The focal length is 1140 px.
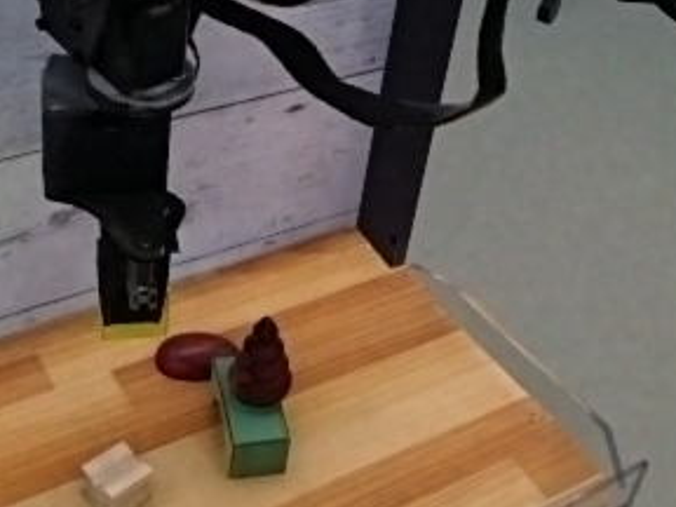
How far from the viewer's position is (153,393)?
616mm

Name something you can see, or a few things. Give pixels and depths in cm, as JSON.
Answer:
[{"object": "beige cross-shaped block", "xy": [106, 482], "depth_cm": 54.4}, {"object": "green arch block", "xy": [249, 444], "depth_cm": 56.2}, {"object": "dark red toy tree", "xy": [264, 372], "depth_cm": 56.5}]

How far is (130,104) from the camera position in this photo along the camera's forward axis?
404mm

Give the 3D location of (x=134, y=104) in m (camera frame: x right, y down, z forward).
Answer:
(-0.072, -0.053, 0.404)

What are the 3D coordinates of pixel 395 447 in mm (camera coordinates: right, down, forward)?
(31, 103, 609)

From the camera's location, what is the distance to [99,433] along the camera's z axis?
59.1 cm

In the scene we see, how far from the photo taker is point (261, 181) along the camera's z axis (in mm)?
667

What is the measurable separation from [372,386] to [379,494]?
2.89 inches

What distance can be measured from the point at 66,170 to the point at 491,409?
308mm

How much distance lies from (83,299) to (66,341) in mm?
27

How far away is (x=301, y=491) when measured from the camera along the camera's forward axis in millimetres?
580

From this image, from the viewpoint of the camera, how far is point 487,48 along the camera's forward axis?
0.281 meters

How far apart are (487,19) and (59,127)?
0.631 feet

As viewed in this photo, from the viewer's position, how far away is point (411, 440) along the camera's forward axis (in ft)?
2.014

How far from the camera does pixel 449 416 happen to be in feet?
2.066
